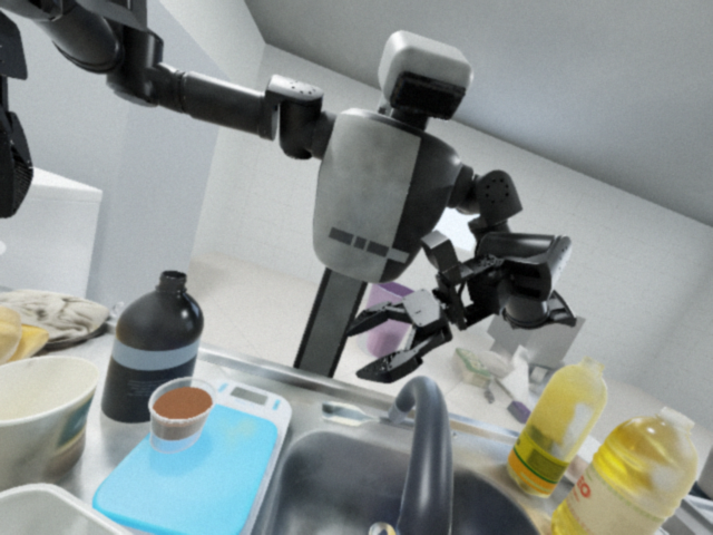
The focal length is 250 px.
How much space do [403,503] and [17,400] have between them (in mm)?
391

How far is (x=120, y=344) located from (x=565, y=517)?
626 millimetres

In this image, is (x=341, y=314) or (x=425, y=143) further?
(x=341, y=314)

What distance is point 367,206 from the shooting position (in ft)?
1.698

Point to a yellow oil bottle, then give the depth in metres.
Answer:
(630, 473), 0.310 metres

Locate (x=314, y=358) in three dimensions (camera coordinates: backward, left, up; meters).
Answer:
(-0.860, 0.142, -0.309)

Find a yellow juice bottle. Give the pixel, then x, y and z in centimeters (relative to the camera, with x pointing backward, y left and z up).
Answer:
(579,412), at (-38.8, -34.3, -22.3)

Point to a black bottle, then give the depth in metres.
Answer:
(149, 353), 0.295 metres

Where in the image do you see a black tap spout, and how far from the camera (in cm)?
[432, 476], 10.6 cm

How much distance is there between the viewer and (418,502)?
99mm

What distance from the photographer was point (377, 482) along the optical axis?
0.419 meters

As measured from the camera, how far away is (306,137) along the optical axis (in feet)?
1.799

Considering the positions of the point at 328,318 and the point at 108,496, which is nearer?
the point at 108,496

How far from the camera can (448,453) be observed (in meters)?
0.119

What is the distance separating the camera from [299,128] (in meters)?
0.539

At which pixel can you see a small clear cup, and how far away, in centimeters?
(181, 410), 27.9 centimeters

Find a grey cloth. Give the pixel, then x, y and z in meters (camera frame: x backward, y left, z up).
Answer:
[32, 303], at (-0.408, 0.523, -0.058)

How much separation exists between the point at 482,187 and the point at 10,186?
67.8cm

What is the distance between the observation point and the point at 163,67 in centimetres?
47.6

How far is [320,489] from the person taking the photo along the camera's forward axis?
41.0 cm

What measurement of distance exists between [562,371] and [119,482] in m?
0.595

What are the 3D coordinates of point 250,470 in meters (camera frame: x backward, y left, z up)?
(-0.282, 0.119, -0.227)

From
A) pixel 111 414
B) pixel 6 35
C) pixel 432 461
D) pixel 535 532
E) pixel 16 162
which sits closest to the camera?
pixel 432 461
